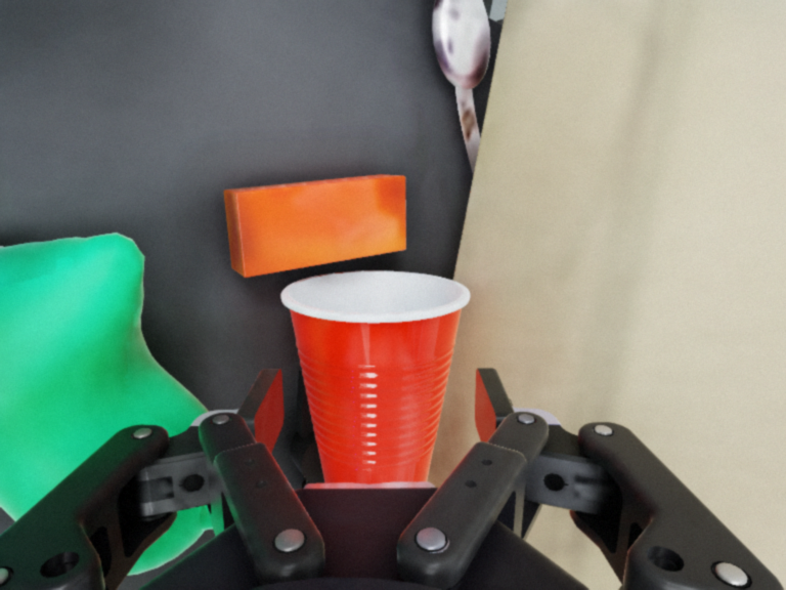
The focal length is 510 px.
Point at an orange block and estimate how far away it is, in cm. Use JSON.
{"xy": [297, 228], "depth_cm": 20.6}
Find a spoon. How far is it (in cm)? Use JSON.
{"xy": [463, 31], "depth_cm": 23.0}
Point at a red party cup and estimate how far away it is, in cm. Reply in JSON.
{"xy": [351, 331], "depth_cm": 17.9}
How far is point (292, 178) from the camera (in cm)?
22.2
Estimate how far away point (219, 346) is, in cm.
22.3
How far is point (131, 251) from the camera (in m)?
0.14
